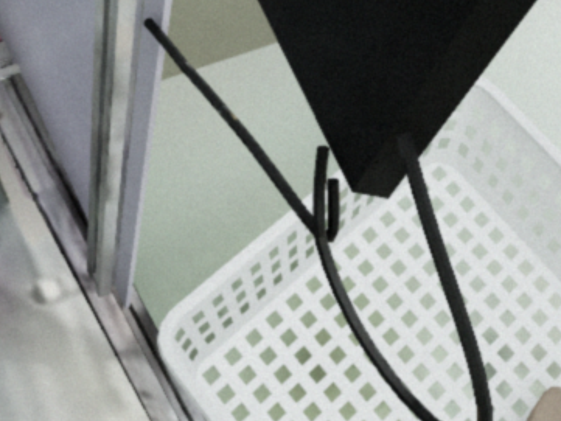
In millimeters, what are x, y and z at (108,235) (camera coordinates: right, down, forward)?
(-128, 18, 757)

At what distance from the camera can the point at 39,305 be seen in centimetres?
85.7

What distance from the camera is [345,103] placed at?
378mm

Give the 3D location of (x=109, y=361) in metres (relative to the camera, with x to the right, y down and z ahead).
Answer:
(-0.141, 0.124, 0.847)

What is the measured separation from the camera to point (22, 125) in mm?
927

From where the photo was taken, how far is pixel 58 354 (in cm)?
84.1

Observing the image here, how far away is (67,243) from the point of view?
885 millimetres

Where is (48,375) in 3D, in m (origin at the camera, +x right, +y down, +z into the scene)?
(-0.188, 0.134, 0.833)

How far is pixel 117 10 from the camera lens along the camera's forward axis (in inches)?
20.09

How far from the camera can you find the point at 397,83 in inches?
13.37

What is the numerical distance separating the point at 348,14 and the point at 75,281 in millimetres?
569

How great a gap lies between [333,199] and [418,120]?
0.235ft

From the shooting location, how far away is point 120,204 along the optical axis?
742 mm

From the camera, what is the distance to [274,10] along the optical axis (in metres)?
0.410
